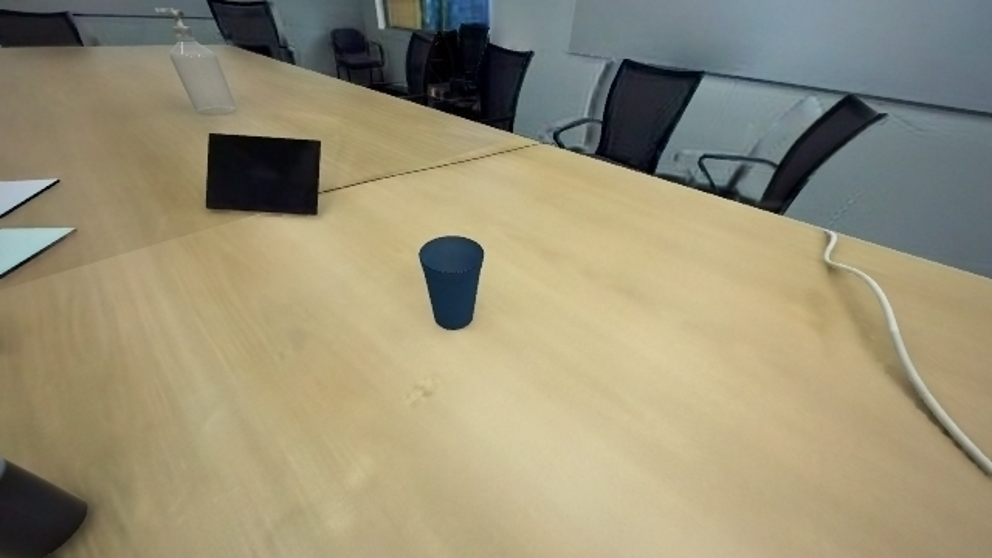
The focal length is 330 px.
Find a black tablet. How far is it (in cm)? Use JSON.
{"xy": [285, 177], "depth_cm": 71.3}
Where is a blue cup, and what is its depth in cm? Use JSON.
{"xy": [439, 264], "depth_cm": 48.7}
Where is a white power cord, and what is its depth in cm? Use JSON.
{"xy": [918, 385], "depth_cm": 44.1}
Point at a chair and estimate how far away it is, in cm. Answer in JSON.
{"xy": [819, 160], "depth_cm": 113.8}
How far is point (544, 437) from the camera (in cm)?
37.5
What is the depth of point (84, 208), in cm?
69.2
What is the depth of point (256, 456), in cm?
34.2
